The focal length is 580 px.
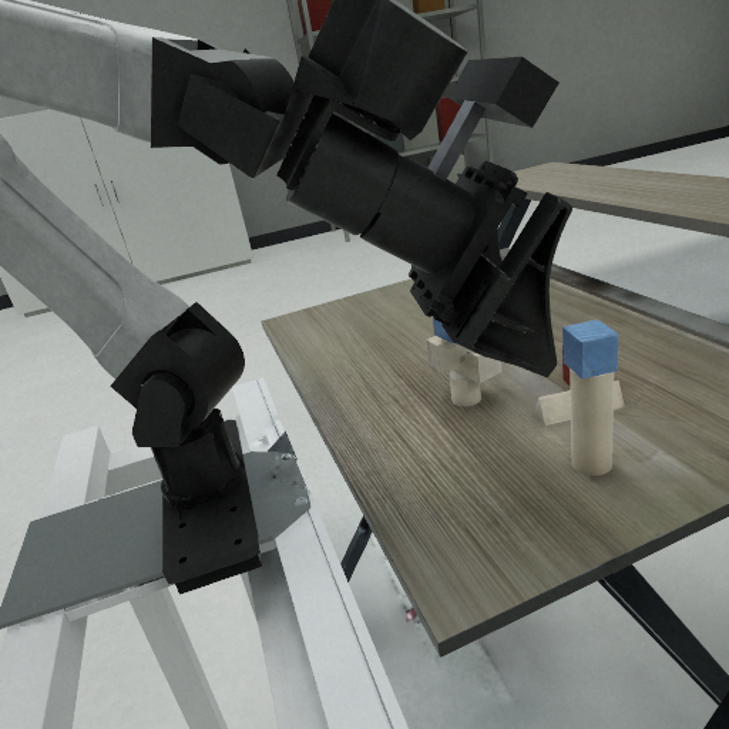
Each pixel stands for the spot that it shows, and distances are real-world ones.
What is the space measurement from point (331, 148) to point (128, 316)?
188 mm

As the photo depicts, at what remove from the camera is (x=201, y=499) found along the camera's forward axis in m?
0.47

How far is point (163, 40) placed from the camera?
0.31 meters

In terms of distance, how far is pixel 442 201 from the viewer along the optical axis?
343mm

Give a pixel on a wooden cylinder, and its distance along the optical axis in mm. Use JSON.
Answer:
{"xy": [464, 389], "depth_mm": 564}

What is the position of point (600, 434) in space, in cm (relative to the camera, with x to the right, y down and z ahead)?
(17.5, 5.2, 43.2)

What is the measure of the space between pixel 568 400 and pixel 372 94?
334 mm

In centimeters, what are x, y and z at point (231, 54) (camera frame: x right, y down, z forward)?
(-7.9, -18.3, 34.3)

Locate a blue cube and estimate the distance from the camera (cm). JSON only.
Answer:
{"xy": [594, 336], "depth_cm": 40.0}

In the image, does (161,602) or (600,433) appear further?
(161,602)

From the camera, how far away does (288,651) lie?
0.41m

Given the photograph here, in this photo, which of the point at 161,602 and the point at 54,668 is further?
the point at 161,602

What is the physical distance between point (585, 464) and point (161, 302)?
0.34m

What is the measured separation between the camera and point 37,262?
403 millimetres

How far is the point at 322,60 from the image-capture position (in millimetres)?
307

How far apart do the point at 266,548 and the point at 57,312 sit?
0.780ft

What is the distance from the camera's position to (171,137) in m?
0.33

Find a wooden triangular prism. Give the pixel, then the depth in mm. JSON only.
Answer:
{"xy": [561, 412], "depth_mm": 521}

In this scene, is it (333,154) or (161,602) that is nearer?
(333,154)

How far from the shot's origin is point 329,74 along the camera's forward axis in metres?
0.31
